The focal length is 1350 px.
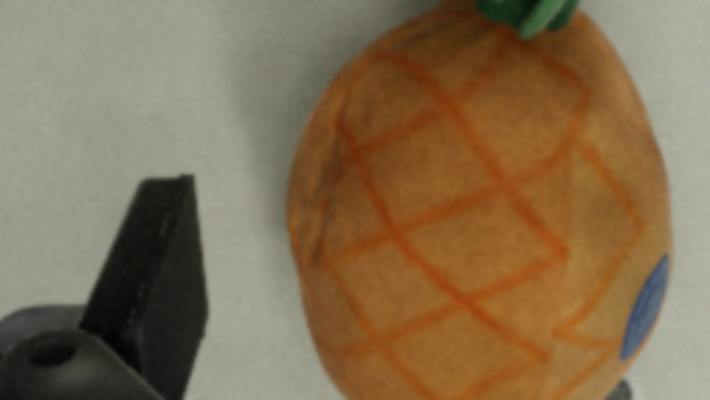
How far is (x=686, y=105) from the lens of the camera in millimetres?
319

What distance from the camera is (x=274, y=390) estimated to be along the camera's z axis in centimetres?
37.1

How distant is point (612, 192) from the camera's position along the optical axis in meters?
0.256

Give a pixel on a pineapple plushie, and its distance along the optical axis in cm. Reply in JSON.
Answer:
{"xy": [491, 102], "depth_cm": 25.0}

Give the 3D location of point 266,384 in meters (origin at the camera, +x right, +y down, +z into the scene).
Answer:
(-0.024, 0.049, 0.371)

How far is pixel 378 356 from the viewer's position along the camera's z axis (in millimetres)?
272

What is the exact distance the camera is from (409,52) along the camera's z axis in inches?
10.27

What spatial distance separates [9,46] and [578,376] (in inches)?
6.13

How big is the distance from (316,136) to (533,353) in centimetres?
6.3

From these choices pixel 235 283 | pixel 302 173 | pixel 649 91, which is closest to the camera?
pixel 302 173

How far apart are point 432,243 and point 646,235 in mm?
43

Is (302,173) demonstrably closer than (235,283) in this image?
Yes

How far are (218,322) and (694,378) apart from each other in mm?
127

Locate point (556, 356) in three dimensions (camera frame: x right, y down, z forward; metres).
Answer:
(0.039, 0.031, 0.264)

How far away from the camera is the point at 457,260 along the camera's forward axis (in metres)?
0.256

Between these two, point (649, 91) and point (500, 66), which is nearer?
point (500, 66)

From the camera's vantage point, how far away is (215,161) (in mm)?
337

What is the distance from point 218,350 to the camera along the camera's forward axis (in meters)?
0.366
